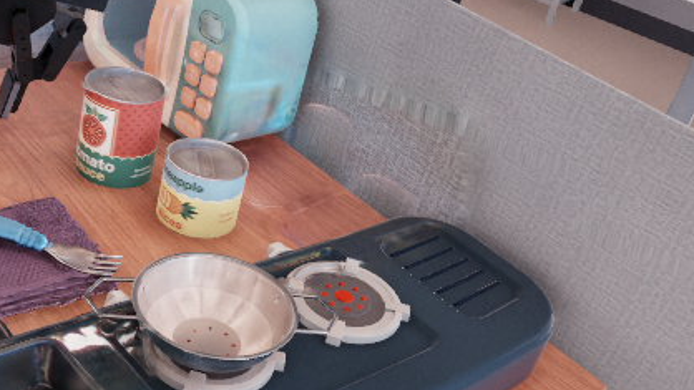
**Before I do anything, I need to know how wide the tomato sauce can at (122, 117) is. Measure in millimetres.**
64

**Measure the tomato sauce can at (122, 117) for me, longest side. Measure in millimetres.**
103

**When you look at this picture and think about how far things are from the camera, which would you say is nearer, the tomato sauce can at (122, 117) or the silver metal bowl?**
silver metal bowl

